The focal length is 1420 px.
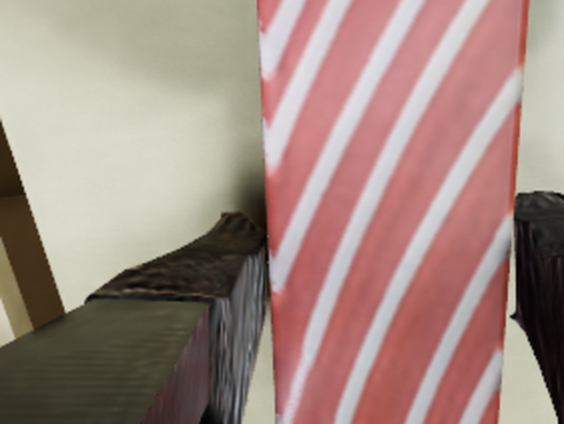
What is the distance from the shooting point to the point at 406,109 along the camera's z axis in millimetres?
131

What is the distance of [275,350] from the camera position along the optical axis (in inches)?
5.82

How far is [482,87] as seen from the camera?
0.424ft

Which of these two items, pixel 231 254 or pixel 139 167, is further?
pixel 139 167

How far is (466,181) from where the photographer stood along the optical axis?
5.32 inches

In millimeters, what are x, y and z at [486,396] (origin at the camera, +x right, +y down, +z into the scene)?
(22, 20, 151)

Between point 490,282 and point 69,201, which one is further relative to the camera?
point 69,201

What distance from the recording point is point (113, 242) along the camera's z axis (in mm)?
177

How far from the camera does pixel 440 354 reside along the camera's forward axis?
14.8 centimetres

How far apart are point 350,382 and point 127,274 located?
0.033 m

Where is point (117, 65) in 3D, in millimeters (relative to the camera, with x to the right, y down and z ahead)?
(-19, -17, 162)

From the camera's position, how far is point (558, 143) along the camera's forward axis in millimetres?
168

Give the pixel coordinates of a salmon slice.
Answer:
[386, 51]

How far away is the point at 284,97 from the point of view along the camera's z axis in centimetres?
13.0

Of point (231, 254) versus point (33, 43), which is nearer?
point (231, 254)

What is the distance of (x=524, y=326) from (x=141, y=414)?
60mm
